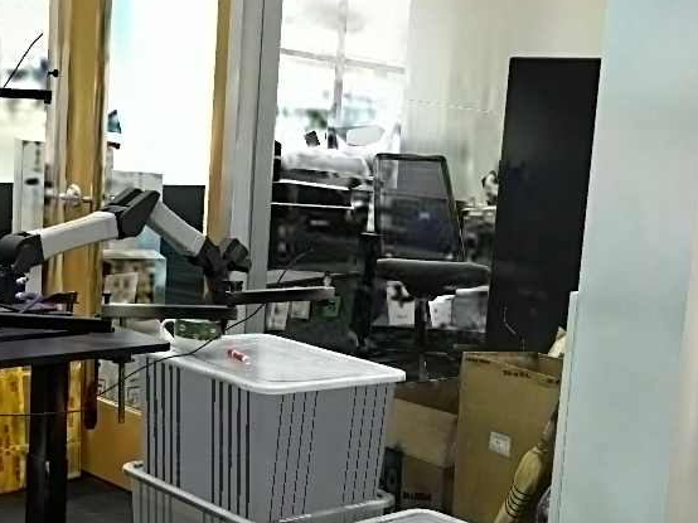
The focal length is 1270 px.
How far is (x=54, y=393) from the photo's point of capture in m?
2.632

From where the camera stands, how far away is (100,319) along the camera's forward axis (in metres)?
2.236

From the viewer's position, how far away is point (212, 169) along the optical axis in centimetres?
359.7

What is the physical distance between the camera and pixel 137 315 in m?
2.248

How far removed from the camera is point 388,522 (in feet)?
9.394

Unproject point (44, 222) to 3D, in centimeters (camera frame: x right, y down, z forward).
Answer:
(-100.0, -12.9, 415.3)

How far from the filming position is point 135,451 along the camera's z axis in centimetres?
391.3

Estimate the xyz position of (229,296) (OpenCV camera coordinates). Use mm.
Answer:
(-215, 64, 2288)

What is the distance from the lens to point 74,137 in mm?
4092

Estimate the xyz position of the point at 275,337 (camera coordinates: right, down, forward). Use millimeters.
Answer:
(-196, 200, 3360)

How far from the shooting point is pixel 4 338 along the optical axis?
2.389 metres

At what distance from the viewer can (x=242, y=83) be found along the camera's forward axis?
3.372 m
